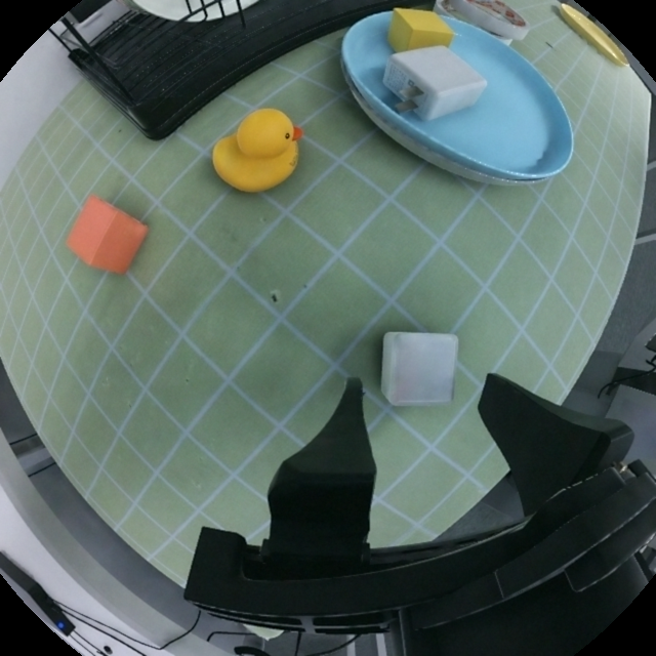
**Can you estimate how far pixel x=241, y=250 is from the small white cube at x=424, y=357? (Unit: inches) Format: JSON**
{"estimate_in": 4.5}

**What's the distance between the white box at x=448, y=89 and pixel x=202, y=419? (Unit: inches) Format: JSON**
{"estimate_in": 9.5}

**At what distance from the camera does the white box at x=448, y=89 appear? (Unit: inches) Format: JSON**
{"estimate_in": 4.3}

